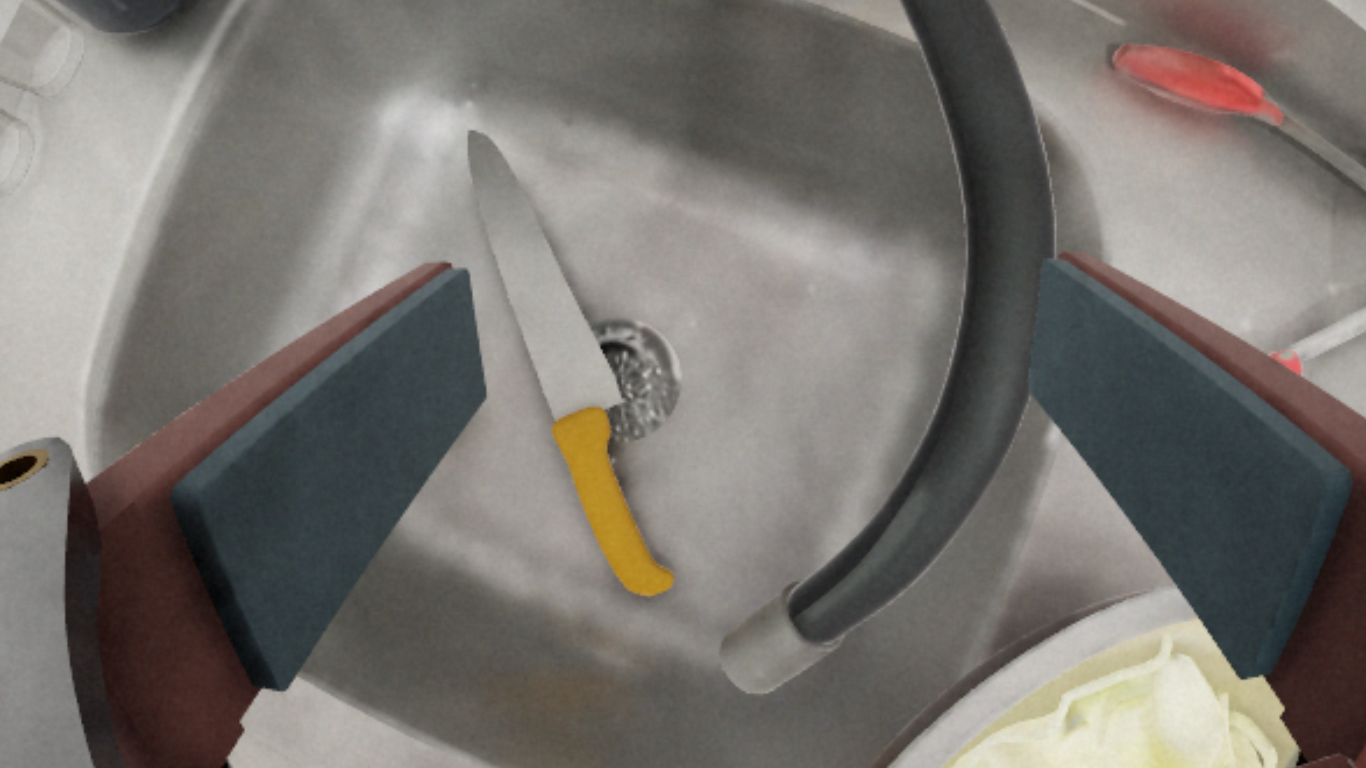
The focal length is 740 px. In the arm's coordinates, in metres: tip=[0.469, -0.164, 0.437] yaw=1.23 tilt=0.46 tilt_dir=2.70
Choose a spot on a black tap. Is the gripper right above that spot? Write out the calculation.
Black tap: pixel (906, 552)
Spot straight below the gripper: (722, 394)
Error right in the image: about 0.045 m
Error up in the image: about -0.056 m
Image right, in the arm's axes = (cos(yaw), sin(yaw)) = (cos(1.23), sin(1.23)) = (0.334, 0.942)
Image up, in the arm's axes = (-sin(yaw), cos(yaw)) = (-0.942, 0.334)
Move = error right * image right + error up * image up = 0.045 * (0.334, 0.942) + (-0.056) * (-0.942, 0.334) = (0.068, 0.024) m
Goal = tip + move = (0.469, -0.164) + (0.068, 0.024) = (0.537, -0.140) m
Distance to move = sqrt(0.068^2 + 0.024^2) = 0.072 m
Lined up (within 0.02 m)? 0.072 >= 0.02, so no
